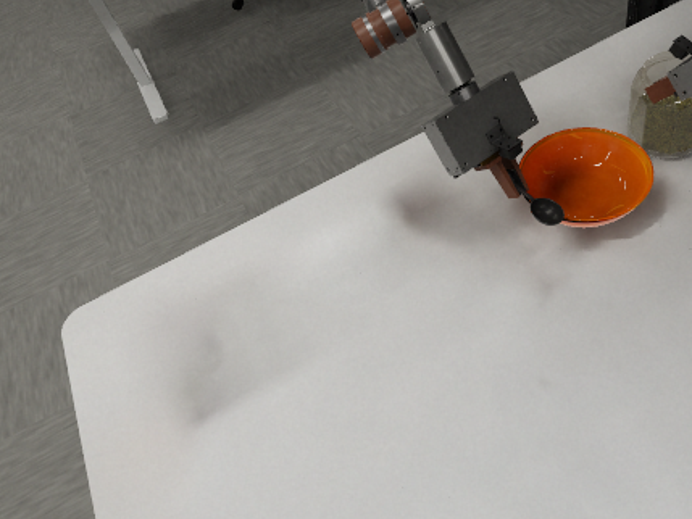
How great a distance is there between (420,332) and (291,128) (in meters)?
1.75

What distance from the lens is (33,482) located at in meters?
1.88

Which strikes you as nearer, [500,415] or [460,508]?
[460,508]

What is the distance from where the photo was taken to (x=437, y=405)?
88.0cm

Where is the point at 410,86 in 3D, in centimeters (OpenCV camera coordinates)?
(25.5, -68.3, 254.3)

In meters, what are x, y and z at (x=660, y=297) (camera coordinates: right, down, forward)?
(0.440, 0.053, 0.889)

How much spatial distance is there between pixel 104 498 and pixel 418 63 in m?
2.12

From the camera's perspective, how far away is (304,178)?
2367 millimetres

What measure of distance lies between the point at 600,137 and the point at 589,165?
4.8cm

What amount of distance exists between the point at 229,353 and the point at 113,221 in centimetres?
163.0

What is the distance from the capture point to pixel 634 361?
0.84m

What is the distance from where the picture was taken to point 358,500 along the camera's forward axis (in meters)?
0.83

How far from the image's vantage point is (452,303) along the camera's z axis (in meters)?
0.97

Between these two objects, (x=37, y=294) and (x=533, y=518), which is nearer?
(x=533, y=518)

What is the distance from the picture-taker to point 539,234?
1007 mm

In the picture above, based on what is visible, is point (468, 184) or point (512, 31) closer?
point (468, 184)

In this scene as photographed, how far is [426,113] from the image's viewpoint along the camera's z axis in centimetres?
242.0
